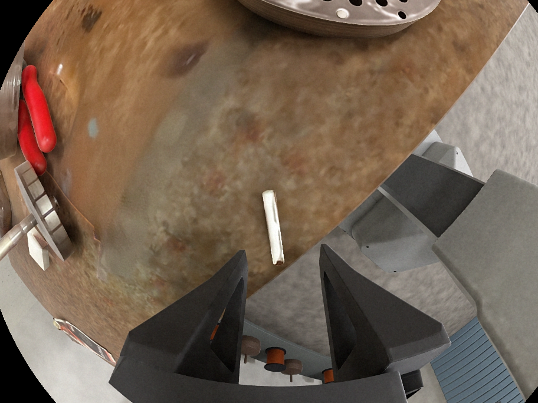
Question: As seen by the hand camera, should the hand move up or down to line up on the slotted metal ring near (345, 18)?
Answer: I'd say up.

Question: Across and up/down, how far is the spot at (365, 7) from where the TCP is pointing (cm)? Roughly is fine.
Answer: 4 centimetres to the right and 13 centimetres up.

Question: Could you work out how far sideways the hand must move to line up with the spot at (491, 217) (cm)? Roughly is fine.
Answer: 26 centimetres to the right or so.

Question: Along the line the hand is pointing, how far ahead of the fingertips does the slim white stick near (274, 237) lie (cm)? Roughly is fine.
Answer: The slim white stick near (274, 237): 2 centimetres.

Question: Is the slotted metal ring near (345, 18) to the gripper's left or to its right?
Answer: The slotted metal ring near (345, 18)? right.

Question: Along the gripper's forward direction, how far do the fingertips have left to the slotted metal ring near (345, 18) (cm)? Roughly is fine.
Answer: Roughly 2 centimetres ahead of the tips.

